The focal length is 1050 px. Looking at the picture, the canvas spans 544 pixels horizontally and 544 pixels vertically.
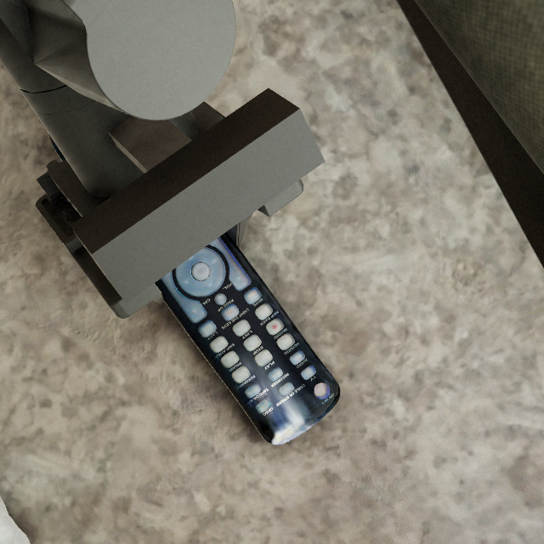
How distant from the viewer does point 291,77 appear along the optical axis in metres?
0.587

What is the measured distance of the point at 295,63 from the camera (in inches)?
23.17

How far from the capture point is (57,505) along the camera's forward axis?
0.547 m

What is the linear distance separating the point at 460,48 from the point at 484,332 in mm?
154

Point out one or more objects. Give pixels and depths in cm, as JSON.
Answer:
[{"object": "black remote control", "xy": [277, 373], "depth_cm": 54.0}]

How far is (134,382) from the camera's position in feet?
1.832

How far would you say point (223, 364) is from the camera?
54.1cm

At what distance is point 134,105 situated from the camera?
346 millimetres

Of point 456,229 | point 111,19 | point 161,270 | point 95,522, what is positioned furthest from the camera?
point 456,229

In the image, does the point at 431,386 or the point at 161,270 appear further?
the point at 431,386

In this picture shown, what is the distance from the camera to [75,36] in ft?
1.099

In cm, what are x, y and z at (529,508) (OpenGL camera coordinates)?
(14.0, -12.8, -56.7)

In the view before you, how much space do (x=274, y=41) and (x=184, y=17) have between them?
0.817 feet

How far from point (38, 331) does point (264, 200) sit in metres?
0.220

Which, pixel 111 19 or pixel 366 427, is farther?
pixel 366 427

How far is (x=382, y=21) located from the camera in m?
0.596

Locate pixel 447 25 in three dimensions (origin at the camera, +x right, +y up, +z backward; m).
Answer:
(0.092, 0.130, -0.551)

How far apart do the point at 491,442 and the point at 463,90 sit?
57.7 cm
